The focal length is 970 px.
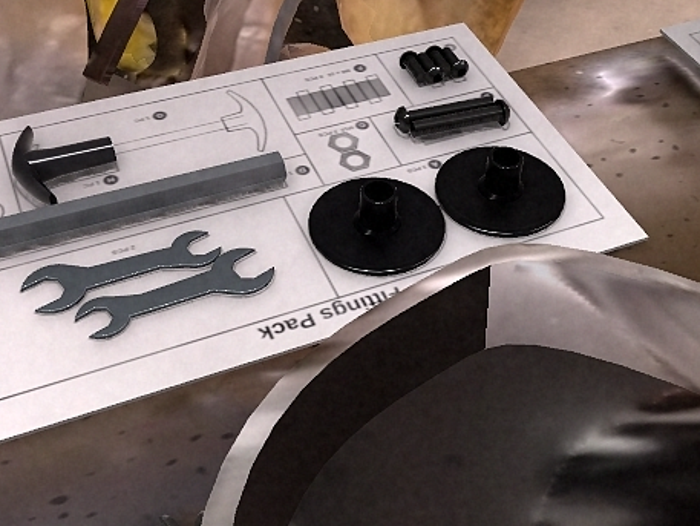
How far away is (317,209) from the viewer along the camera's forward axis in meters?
0.54

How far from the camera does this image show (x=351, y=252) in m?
0.52

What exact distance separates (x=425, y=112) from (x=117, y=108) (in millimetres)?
189

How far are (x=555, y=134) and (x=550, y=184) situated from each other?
0.05m

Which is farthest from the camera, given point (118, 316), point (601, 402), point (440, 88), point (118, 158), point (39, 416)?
point (440, 88)

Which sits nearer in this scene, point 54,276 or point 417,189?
point 54,276

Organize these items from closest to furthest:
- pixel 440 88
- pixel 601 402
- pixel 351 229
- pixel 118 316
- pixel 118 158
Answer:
pixel 601 402
pixel 118 316
pixel 351 229
pixel 118 158
pixel 440 88

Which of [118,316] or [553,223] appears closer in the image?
[118,316]

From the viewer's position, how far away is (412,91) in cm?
62.4

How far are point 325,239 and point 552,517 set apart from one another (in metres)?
0.27

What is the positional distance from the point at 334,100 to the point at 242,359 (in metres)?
0.21

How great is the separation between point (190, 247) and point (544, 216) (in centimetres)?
19.6

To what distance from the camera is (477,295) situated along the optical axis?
13.12 inches

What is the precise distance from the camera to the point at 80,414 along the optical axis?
1.472ft

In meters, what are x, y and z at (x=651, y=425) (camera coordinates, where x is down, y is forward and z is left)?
(0.055, 0.320, -0.102)

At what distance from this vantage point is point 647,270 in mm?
329

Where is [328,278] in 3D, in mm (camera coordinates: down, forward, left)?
(8, 510, 11)

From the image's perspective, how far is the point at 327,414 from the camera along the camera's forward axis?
304 mm

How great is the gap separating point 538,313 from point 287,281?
0.634 feet

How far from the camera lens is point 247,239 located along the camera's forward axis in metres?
0.53

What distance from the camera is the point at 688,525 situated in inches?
11.32

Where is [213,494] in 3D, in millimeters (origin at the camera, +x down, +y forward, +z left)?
(62, 259, 36)

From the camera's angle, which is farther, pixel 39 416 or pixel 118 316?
pixel 118 316
